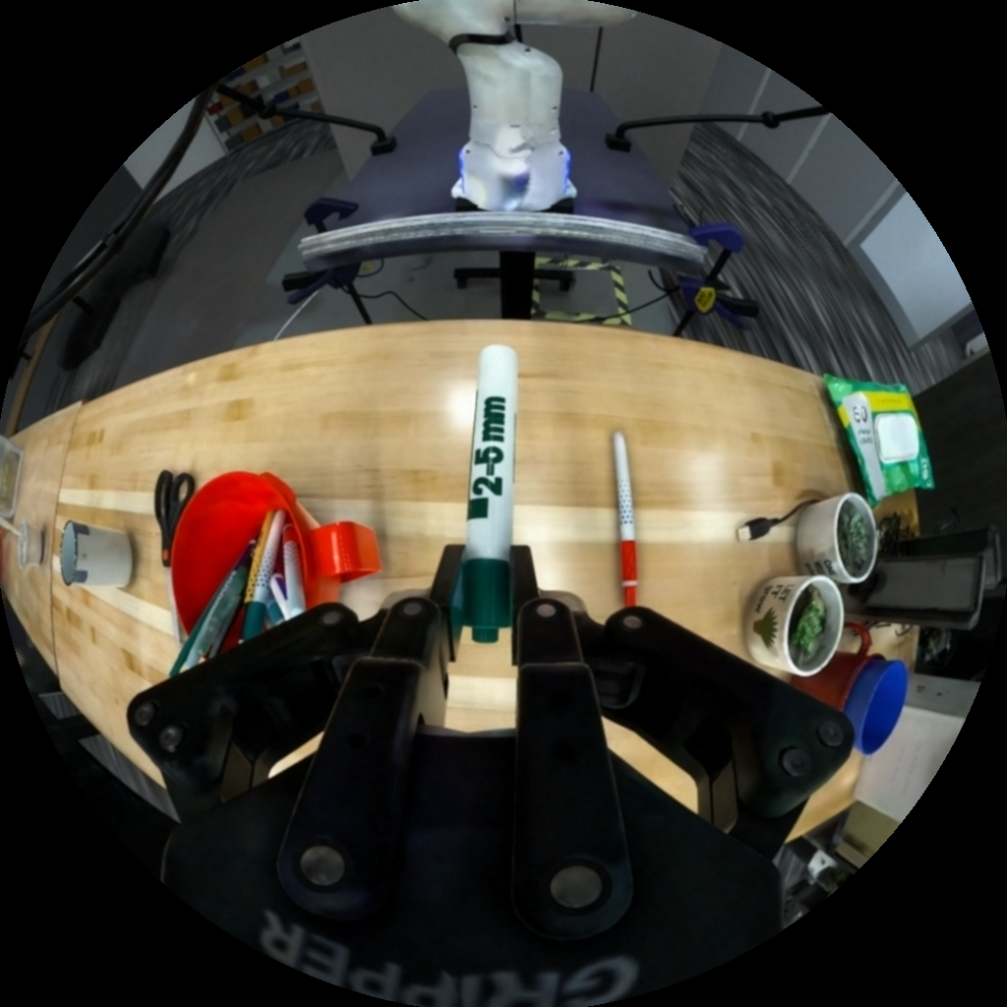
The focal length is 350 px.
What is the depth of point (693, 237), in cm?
33.9
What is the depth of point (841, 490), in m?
0.262
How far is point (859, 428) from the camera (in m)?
0.250
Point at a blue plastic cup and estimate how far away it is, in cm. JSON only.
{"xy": [855, 688], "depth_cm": 14.7}
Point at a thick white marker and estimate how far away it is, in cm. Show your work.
Location: (485, 487)
Opposite edges: (471, 452), (515, 453)
Span in the image = √((515 − 471)² + (453 − 452)²) = 44 px
Actual span ≈ 1.6 cm
Depth = focal length × actual span / span in the image = 350 × 1.6 / 44 = 12.7 cm
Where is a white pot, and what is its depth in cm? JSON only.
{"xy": [850, 551], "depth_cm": 19.8}
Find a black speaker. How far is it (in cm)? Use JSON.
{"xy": [872, 601], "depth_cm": 19.0}
